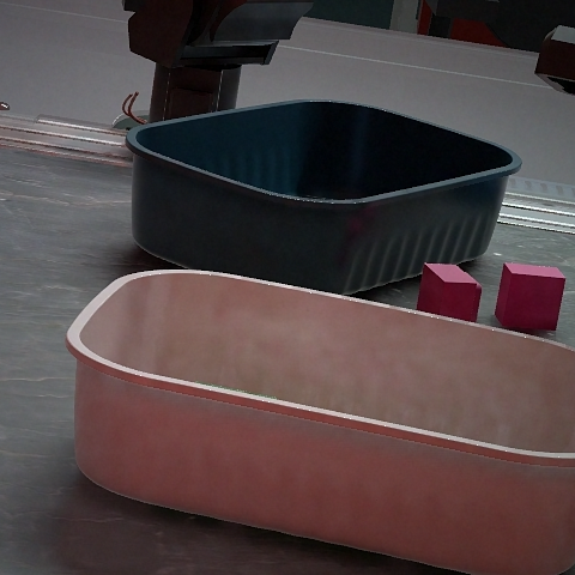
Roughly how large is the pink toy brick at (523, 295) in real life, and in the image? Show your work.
Real size ≈ 3.6 cm
Edge pixels: (498, 293), (561, 299)
Size in the image = √((561 − 498)² + (299 − 293)²) = 63 px
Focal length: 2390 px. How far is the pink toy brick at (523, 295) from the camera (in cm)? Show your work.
Depth = focal length × real size ÷ size in the image = 2390 × 3.6 ÷ 63 = 136.6 cm
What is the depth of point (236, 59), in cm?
158.2
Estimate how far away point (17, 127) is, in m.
1.613
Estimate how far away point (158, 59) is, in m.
1.558
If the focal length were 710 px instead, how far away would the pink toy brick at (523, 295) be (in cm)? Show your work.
Depth = focal length × real size ÷ size in the image = 710 × 3.6 ÷ 63 = 40.6 cm
